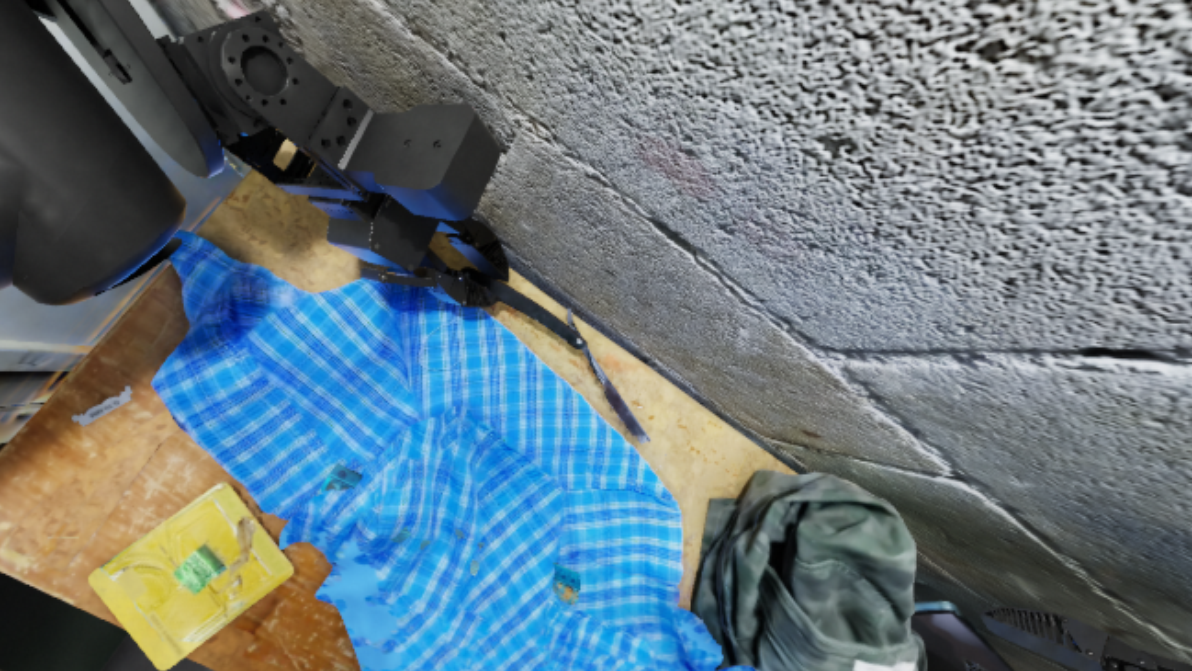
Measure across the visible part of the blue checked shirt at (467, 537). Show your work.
Physical span ≈ 30.9 cm
Edge pixels: (342, 619), (624, 437)
Apparent span = √((624 - 342)² + (619 - 437)²) = 336 px
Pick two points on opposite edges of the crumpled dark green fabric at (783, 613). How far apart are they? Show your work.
Physical span ≈ 19.0 cm
Edge pixels: (705, 626), (912, 593)
Apparent span = √((912 - 705)² + (626 - 593)²) = 210 px
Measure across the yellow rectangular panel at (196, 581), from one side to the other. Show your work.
Physical span ≈ 10.0 cm
Edge pixels: (155, 527), (227, 622)
Apparent span = √((227 - 155)² + (622 - 527)²) = 119 px
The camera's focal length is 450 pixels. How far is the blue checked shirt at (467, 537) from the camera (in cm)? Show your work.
Depth = focal length × physical span / apparent span = 450 × 30.9 / 336 = 41.4 cm
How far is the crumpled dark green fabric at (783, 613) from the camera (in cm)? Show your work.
Depth = focal length × physical span / apparent span = 450 × 19.0 / 210 = 40.7 cm
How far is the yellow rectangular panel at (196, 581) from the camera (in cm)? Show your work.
Depth = focal length × physical span / apparent span = 450 × 10.0 / 119 = 37.8 cm
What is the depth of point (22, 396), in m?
0.62
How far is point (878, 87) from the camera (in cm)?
14.0
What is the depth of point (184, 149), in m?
0.23
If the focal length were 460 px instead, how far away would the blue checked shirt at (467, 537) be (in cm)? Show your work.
Depth = focal length × physical span / apparent span = 460 × 30.9 / 336 = 42.3 cm
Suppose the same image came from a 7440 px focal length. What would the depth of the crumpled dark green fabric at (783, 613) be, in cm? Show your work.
Depth = focal length × physical span / apparent span = 7440 × 19.0 / 210 = 673.1 cm
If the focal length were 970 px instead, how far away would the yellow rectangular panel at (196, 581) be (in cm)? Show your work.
Depth = focal length × physical span / apparent span = 970 × 10.0 / 119 = 81.5 cm
